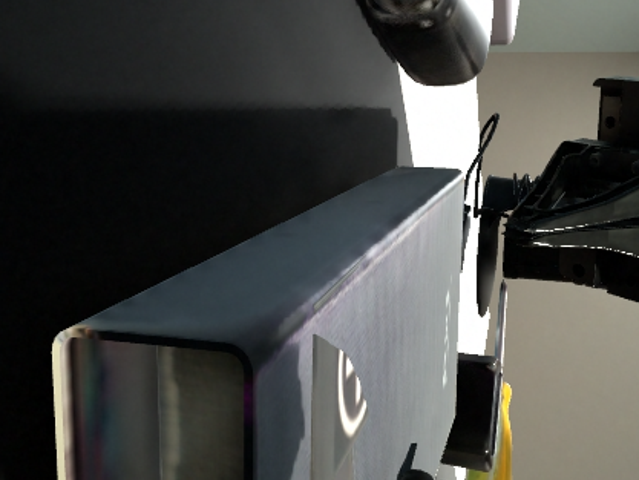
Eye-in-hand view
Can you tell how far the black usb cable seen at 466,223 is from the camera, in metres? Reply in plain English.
0.452 m from the camera.
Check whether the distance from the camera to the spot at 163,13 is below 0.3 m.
yep
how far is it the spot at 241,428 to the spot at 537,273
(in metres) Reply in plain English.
That's roughly 0.510 m.
